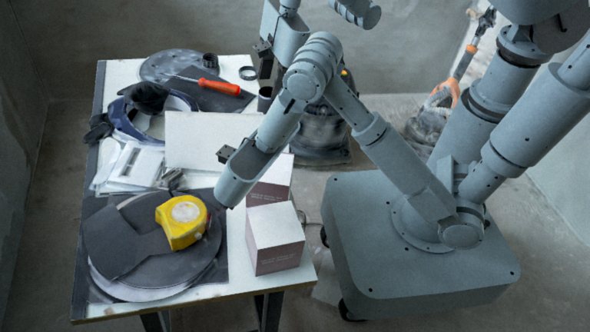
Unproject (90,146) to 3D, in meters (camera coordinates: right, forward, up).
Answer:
(-0.453, 0.940, 0.043)

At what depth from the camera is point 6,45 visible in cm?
171.1

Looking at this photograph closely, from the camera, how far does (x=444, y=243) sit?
26.39 inches

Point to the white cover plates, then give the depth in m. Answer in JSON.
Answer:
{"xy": [137, 175], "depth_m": 0.877}

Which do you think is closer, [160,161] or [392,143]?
[392,143]

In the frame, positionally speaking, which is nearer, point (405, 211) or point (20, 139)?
point (405, 211)

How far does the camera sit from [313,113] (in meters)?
1.82

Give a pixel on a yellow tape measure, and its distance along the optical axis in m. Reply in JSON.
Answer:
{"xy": [183, 230], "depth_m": 0.744}

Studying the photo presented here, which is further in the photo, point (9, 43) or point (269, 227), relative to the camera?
point (9, 43)

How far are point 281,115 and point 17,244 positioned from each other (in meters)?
1.51

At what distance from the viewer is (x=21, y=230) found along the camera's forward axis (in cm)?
163.7

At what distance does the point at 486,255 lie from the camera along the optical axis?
1367mm

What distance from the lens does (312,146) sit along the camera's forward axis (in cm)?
198.0

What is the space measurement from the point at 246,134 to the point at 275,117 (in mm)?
383

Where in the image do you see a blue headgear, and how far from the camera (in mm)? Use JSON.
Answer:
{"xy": [121, 110], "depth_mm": 987}

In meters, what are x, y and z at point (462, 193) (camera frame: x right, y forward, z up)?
(0.262, 0.663, -0.043)

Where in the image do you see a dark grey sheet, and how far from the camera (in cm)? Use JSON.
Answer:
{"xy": [145, 210], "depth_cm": 81.7}

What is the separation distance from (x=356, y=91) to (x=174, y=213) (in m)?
1.30

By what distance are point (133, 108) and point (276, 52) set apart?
386mm

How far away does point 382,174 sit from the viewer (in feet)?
5.14

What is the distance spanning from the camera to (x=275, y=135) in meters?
0.57
